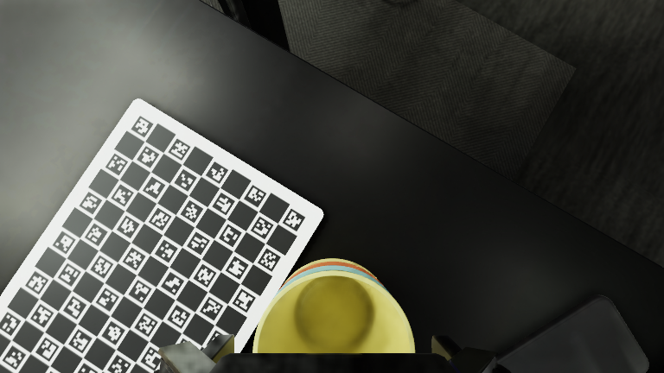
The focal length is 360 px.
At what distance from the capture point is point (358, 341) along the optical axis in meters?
0.245

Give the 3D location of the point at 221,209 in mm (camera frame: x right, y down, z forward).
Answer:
(-96, 20, 312)

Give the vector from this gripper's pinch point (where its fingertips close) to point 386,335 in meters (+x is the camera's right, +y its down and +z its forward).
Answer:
(0.032, 0.013, 0.046)

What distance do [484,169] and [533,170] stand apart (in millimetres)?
876

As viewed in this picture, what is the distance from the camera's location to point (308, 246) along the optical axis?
12.40 inches

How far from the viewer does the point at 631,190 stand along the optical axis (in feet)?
3.469

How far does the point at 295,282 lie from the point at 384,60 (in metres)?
1.036

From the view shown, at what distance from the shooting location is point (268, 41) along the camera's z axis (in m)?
0.334

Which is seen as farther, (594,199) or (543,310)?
(594,199)

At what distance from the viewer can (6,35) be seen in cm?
33.6

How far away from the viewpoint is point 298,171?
0.322 metres

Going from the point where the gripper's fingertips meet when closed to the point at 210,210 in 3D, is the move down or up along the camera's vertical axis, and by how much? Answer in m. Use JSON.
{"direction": "up", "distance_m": 0.054}

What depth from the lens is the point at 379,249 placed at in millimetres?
314

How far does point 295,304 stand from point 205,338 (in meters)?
0.111

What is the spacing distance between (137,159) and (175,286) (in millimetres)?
116

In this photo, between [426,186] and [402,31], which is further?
[402,31]

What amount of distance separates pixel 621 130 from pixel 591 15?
36.9 centimetres

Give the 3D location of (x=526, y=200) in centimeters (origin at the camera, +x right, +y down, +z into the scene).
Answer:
(17.3, 1.3, 31.8)

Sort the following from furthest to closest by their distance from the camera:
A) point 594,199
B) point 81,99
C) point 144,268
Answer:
1. point 594,199
2. point 81,99
3. point 144,268

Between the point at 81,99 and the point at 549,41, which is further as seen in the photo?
the point at 549,41

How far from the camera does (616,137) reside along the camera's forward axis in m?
1.073

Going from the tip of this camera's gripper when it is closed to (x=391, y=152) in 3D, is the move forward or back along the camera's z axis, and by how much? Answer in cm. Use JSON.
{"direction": "forward", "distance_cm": 15.6}

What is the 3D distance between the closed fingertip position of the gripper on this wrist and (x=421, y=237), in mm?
171

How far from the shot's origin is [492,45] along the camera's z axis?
3.616 ft

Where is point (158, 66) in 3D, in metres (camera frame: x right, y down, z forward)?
(-0.160, -0.111, 0.332)

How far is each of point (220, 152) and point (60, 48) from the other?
0.603 feet

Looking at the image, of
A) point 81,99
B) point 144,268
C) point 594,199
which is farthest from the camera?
point 594,199
